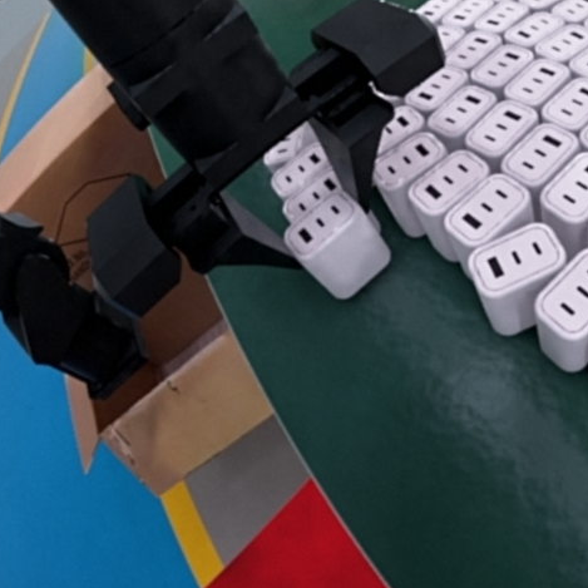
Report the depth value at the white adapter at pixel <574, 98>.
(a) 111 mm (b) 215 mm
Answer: (b) 215 mm
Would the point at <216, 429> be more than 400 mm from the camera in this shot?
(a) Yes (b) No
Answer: (a) Yes
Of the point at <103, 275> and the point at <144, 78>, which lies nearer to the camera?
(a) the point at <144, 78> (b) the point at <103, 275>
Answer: (a) the point at <144, 78>
